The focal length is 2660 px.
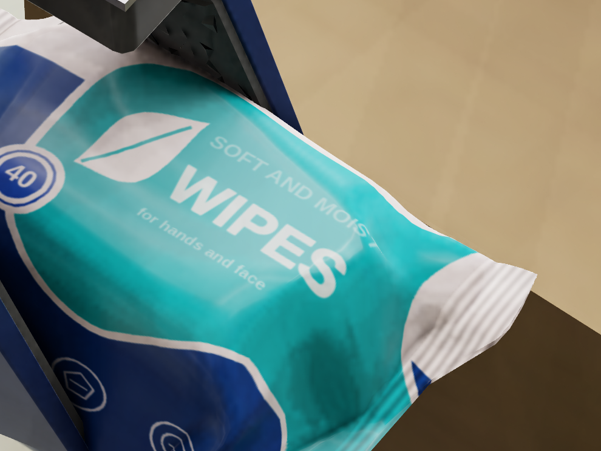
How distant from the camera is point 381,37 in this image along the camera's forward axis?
2.065 ft

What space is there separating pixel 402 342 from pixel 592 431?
12.2 cm

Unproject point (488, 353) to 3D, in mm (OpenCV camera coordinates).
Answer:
(43, 29, 610)

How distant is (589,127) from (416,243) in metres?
0.130

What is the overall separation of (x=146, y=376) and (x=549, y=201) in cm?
15.5

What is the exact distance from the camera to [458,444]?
64.3 cm

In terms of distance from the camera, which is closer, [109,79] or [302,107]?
[109,79]

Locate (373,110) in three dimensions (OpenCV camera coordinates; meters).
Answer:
(0.017, -0.026, 0.615)

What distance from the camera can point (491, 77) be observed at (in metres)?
0.623

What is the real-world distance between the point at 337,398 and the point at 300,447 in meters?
0.011

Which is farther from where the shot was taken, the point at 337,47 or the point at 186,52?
the point at 337,47

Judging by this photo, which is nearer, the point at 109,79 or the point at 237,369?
the point at 237,369

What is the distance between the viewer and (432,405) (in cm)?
64.0

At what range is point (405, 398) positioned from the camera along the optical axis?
49.1cm

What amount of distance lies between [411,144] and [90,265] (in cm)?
14.9

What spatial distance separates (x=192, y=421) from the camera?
472mm

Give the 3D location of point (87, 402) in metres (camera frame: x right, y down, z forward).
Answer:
(-0.039, 0.032, 0.486)

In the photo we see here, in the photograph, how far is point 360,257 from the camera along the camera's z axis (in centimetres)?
48.0

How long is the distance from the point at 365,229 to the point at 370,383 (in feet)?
0.092

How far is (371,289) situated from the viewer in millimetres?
481

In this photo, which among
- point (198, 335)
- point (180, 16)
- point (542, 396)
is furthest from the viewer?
point (542, 396)

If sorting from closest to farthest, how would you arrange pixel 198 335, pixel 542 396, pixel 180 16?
pixel 198 335 → pixel 180 16 → pixel 542 396

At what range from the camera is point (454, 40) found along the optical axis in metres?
0.630
